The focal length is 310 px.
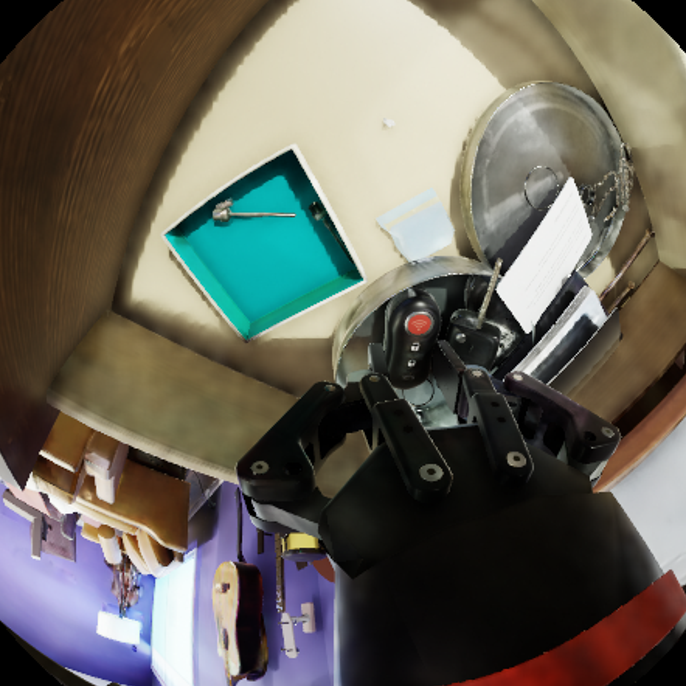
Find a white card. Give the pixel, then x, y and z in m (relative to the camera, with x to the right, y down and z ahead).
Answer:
(565,219), at (0.126, -0.070, 0.132)

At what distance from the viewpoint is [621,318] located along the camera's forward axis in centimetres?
18.4

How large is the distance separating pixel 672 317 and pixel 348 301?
0.259 metres

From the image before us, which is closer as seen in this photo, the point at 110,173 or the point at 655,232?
the point at 110,173

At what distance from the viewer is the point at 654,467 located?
0.096m

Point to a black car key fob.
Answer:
(410, 308)

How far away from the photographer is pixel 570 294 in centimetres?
15.3

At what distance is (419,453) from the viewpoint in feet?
0.256

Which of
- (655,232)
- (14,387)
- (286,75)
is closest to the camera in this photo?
(14,387)

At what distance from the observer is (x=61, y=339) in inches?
3.73

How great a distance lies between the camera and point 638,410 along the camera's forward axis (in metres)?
0.324

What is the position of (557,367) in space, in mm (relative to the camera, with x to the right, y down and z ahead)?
(139, 16, 165)

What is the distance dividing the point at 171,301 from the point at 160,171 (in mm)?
73

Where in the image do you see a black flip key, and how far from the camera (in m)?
(463, 328), 0.157 m

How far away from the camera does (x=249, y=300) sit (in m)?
0.158

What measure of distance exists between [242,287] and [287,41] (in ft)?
0.409

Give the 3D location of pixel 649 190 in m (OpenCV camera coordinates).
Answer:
(0.209, -0.105, 0.115)

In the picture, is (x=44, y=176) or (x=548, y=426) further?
(x=548, y=426)

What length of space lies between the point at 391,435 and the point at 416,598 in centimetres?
5.4

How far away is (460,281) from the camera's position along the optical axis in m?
0.165

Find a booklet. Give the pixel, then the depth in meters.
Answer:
(585, 320), 0.146 meters

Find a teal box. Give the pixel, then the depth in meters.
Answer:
[250,252], 0.142 meters
